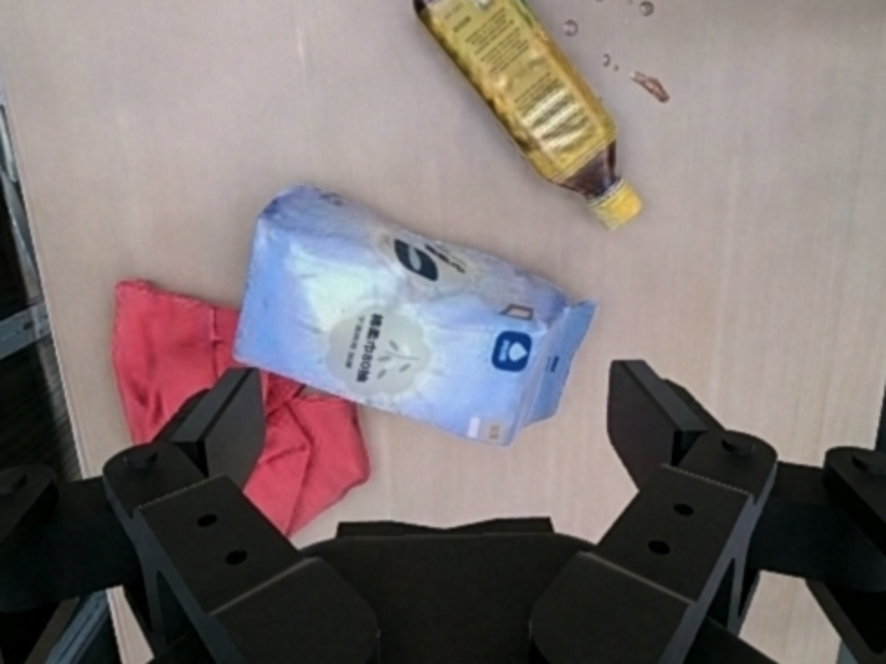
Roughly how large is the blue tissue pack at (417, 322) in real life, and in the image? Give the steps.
Real size ≈ 24.4 cm
Endpoints: (248, 264), (567, 374)
Size in pixels = √((567 − 248)² + (374 − 264)²) = 337 px
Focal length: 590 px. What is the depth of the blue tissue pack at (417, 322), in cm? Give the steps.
Distance = focal length × real size / size in pixels = 590 × 24.4 / 337 = 42.7 cm
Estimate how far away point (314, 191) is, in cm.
44.2
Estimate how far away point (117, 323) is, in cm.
46.3
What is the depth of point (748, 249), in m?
0.47
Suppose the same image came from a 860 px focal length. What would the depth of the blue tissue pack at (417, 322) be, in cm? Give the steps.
Distance = focal length × real size / size in pixels = 860 × 24.4 / 337 = 62.3 cm
